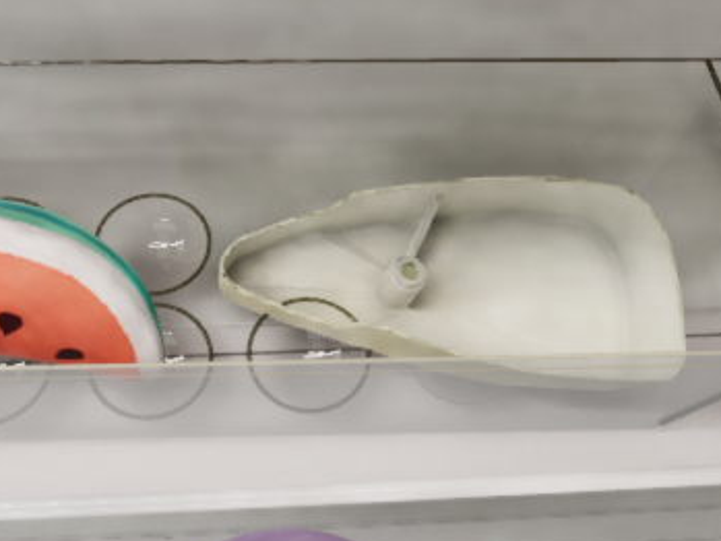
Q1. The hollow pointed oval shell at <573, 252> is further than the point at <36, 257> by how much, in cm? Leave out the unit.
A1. 7.5

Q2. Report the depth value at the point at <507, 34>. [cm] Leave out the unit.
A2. 30.8

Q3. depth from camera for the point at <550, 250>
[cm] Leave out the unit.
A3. 30.0

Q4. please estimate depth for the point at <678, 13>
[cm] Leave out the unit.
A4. 31.0

